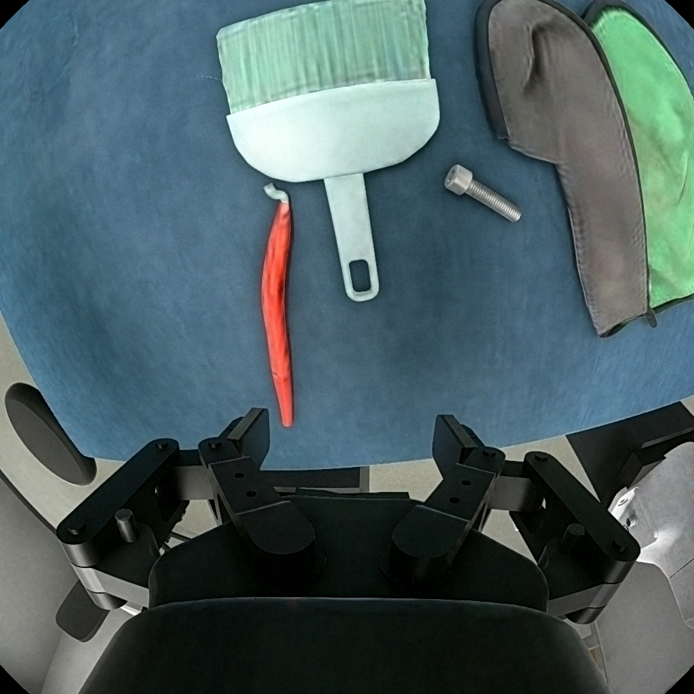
Q: distance camera the small silver rod seen at [482, 194]
A: 507 mm
B: 283 mm
C: 158 mm
A: C: 158 mm
Q: I'm wondering how far the small silver rod seen at [482, 194] is from point [627, 554].
A: 645 mm
B: 338 mm
C: 177 mm
A: C: 177 mm
Q: Please give distance of point [346, 59] from the hand brush seen at [289, 92].
A: 37 mm
B: 23 mm
A: A: 37 mm
